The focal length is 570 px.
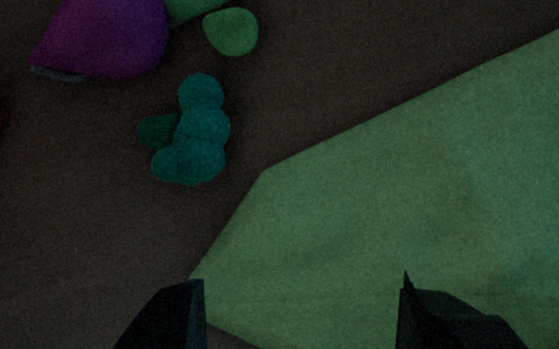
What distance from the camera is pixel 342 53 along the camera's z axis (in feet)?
1.019

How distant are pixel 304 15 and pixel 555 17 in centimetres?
13.3

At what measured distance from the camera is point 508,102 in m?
0.279

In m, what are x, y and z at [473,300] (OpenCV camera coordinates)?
(0.090, 0.059, 0.262)

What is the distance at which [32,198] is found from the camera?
0.321 metres

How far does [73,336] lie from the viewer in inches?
12.33

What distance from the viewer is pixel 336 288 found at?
0.923 ft

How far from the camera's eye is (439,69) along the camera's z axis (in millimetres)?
305

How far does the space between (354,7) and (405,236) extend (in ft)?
0.422

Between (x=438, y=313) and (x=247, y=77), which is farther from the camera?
(x=247, y=77)

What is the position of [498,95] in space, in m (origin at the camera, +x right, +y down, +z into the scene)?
(0.109, -0.039, 0.281)

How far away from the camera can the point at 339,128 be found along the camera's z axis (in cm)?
30.8

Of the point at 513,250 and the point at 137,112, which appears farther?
the point at 137,112

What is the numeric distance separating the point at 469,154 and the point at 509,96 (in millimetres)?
38

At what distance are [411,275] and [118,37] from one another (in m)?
0.183

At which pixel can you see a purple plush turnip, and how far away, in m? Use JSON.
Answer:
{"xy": [113, 41], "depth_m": 0.280}

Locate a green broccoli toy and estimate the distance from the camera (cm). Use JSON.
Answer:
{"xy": [200, 160], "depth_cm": 27.8}

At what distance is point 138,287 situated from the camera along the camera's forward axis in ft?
1.023

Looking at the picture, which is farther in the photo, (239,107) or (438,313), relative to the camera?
(239,107)
